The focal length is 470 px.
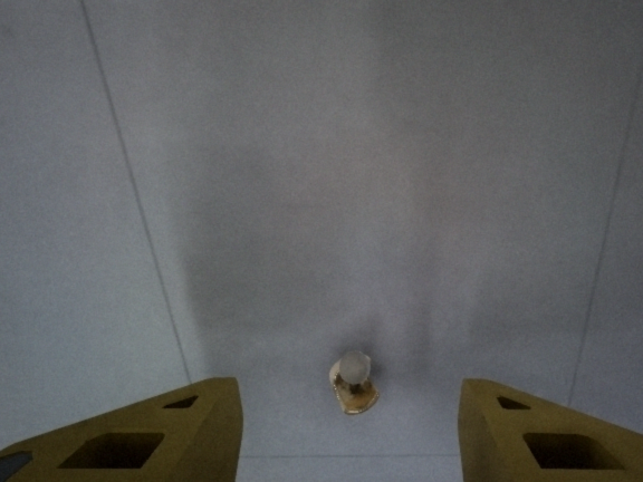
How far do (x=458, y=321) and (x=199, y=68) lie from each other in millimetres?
72

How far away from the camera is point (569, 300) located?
0.312ft

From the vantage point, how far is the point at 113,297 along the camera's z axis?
106 mm

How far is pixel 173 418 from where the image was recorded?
0.242 ft

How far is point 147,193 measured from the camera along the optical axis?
0.306ft

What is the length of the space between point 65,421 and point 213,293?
0.06 meters

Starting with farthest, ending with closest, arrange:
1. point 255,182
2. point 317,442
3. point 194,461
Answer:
point 317,442 → point 255,182 → point 194,461

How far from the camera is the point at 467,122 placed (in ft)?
0.26

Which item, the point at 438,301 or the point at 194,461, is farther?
the point at 438,301

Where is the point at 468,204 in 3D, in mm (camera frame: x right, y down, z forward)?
(28, -7, 88)

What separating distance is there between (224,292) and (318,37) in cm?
5.5

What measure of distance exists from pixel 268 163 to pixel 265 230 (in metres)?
0.01

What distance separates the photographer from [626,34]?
71 mm

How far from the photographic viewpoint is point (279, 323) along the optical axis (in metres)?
0.10

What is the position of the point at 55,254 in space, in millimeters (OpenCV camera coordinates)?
(-55, 3, 102)

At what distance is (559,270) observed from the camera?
0.302 feet

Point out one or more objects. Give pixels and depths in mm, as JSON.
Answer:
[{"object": "gold earring", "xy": [348, 379], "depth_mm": 97}]
